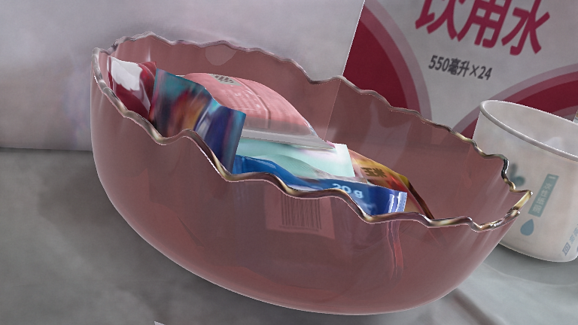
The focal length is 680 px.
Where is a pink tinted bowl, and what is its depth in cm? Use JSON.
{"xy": [296, 240], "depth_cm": 25.6}
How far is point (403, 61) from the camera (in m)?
0.58
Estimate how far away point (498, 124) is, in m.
0.45
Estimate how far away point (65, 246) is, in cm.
30.9
